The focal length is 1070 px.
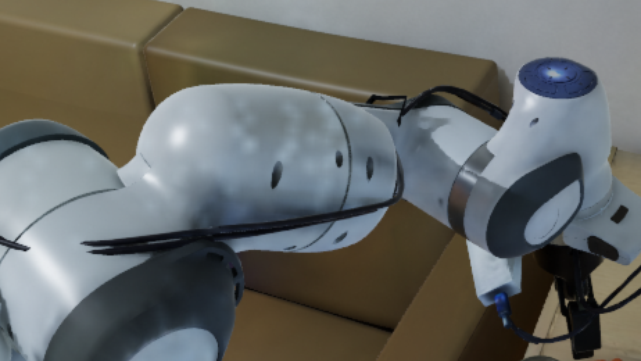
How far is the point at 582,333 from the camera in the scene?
1.04 metres

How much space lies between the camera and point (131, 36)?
1828 millimetres

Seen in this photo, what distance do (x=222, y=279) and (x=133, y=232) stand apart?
0.06 metres

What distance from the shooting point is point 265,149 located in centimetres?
65.0

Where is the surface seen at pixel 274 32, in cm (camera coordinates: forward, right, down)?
(178.0, -7.7, -24.5)

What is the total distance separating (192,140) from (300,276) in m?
1.23

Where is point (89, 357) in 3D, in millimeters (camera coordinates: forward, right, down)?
(579, -119, 91)

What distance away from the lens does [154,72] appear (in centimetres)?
181.9

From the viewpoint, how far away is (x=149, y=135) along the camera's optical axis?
663mm

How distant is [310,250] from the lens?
732 millimetres

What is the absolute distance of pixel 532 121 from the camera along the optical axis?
88.7 cm

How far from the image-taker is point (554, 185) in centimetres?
87.9

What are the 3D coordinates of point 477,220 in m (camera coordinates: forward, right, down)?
(0.885, 0.131, 0.033)

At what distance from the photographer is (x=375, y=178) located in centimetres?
71.7
